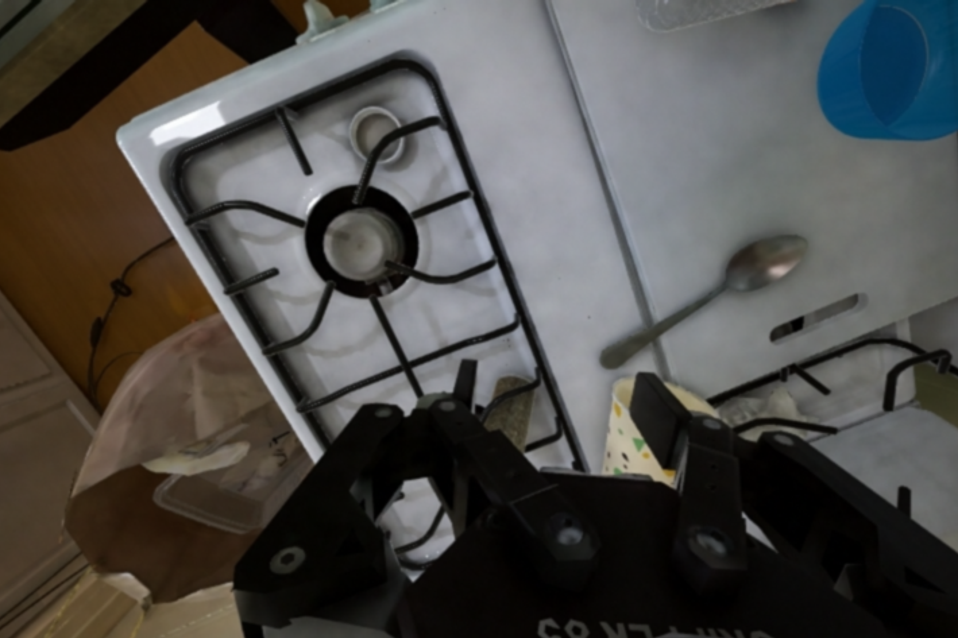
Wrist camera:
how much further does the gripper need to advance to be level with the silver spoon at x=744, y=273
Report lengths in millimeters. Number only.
184

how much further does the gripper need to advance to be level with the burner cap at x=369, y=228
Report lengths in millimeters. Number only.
184

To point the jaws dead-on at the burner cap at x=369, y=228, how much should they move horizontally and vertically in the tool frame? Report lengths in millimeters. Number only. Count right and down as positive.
-137, -53

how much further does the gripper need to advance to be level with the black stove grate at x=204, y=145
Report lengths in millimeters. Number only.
171

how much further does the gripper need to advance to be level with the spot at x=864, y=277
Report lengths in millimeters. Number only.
193

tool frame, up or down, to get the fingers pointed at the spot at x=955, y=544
down

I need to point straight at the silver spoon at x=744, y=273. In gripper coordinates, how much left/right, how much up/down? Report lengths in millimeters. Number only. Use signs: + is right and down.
197, -14

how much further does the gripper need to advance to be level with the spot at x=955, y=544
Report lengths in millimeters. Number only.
89

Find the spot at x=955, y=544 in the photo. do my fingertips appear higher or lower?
higher

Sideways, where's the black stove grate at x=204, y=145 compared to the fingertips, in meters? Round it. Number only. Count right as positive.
-0.26

